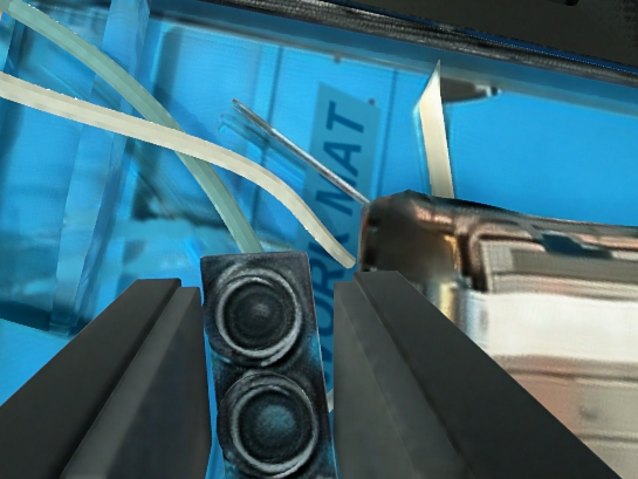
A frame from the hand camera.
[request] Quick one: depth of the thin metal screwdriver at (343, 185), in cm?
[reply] 12.6
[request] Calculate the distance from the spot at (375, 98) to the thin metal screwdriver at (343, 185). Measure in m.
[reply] 0.030
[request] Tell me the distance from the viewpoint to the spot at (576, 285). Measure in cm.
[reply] 10.3
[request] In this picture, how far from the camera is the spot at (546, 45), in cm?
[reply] 12.1
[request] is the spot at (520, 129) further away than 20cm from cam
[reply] no
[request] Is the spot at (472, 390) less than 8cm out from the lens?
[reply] yes
